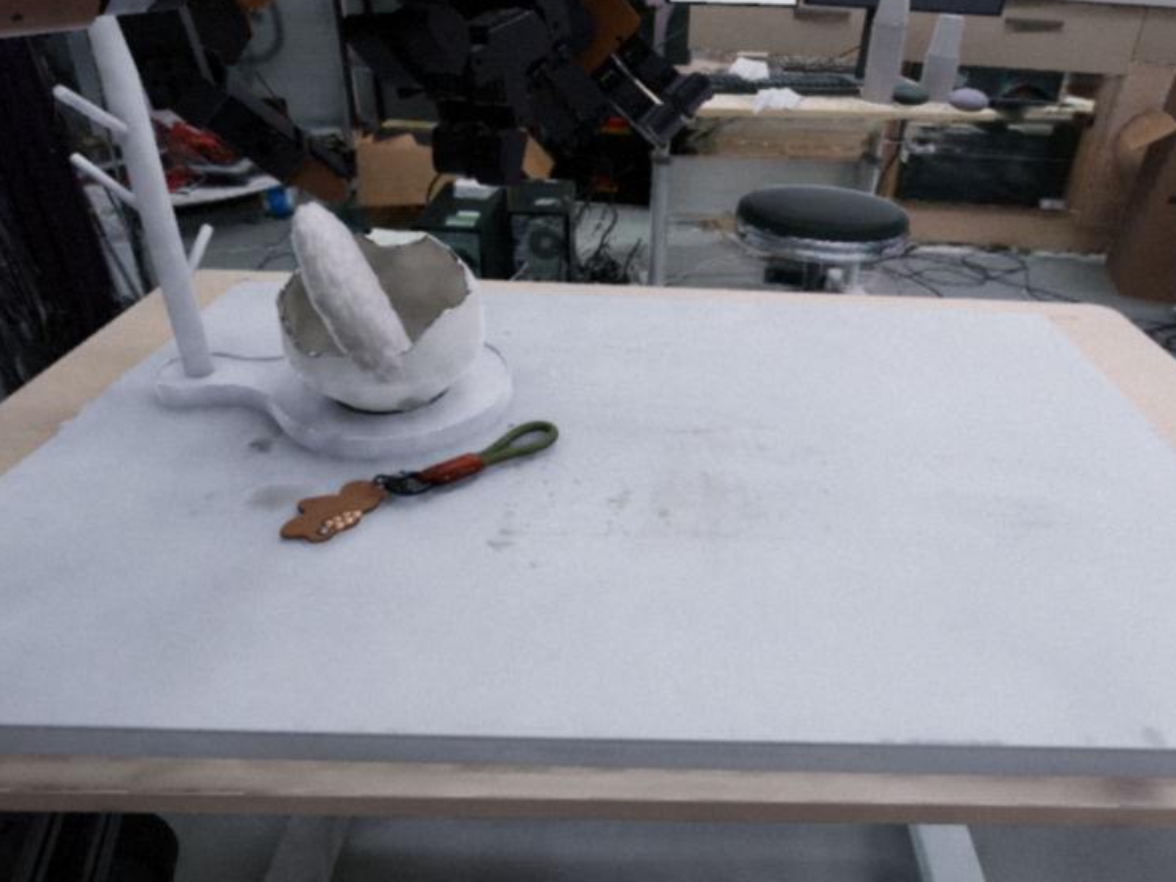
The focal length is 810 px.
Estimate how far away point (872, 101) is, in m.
1.808
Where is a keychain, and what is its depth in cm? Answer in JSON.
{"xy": [331, 507], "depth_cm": 48.4}
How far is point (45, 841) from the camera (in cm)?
57.1
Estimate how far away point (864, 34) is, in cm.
201.8
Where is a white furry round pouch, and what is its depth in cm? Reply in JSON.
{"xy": [329, 292], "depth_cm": 47.6}
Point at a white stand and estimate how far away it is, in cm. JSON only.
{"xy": [394, 434], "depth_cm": 54.0}
